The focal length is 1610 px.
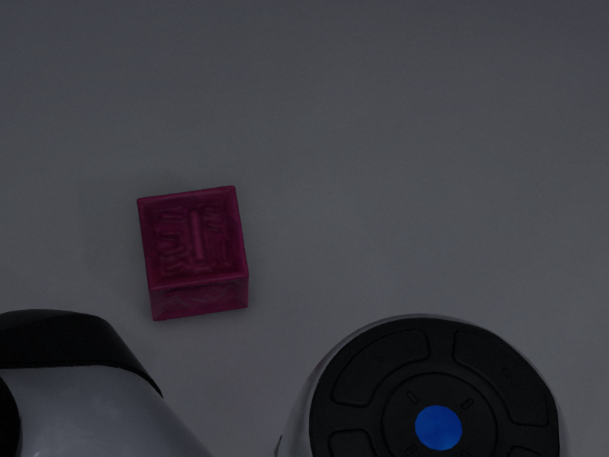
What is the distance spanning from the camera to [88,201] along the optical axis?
3.031ft

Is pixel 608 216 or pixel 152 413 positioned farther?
pixel 608 216

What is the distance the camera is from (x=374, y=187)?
93.3 cm

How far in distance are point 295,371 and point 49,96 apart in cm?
22.0

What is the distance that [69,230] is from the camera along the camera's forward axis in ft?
3.010

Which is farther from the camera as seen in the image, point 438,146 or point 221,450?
point 438,146

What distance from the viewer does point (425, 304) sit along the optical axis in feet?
2.981

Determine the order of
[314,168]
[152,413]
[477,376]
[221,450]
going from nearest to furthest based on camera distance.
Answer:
[477,376]
[152,413]
[221,450]
[314,168]

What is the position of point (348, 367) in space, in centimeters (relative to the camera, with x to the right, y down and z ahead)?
(1.2, 3.8, 43.7)

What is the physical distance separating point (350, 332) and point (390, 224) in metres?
0.069

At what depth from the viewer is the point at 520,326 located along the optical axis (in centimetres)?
90.6

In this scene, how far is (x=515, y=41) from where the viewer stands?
0.969 m

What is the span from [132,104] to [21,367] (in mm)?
499

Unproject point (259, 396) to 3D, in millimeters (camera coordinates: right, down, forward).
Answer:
(-25, 92, 887)

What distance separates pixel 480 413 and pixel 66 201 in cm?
52.6

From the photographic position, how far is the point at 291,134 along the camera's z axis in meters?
0.943

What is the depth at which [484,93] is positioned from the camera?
3.137 ft
